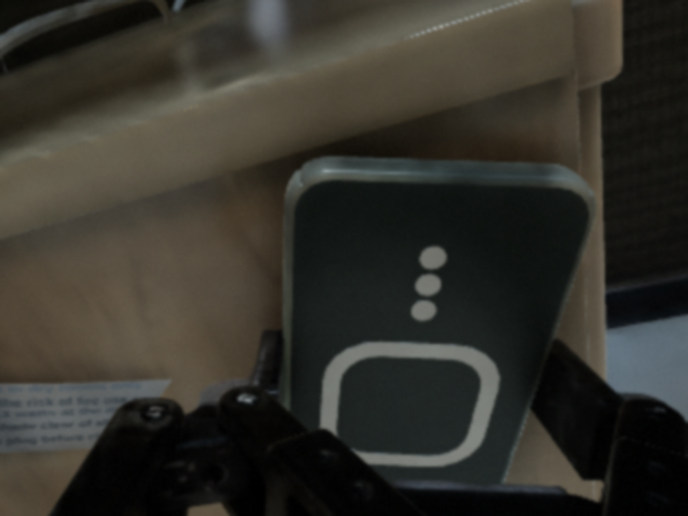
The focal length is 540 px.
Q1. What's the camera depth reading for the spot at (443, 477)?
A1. Roughly 7.0 inches

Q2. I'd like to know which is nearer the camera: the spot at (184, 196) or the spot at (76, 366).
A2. The spot at (184, 196)

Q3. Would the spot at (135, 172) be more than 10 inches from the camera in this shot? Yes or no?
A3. No

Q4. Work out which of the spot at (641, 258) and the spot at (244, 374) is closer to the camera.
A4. The spot at (244, 374)

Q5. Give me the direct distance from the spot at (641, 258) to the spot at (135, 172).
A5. Roughly 41.9 inches

